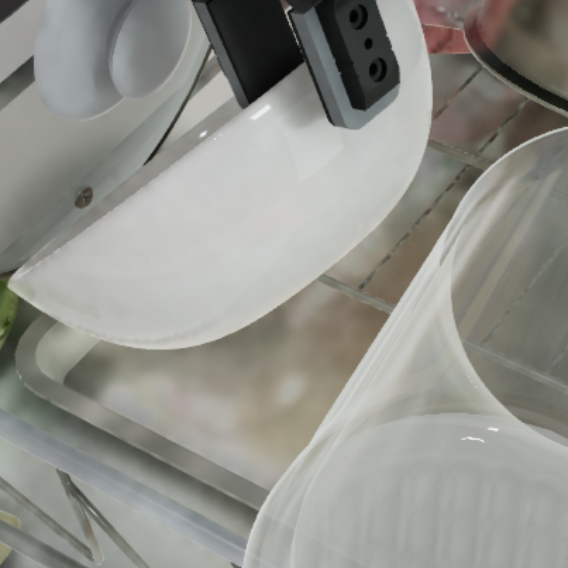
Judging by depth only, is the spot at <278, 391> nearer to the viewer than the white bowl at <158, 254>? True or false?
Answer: false
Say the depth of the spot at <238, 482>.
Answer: approximately 60.3 cm
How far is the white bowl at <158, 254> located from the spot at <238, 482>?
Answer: approximately 10.4 cm
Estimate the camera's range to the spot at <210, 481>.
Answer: approximately 60.4 cm
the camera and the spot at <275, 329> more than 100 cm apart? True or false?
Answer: false
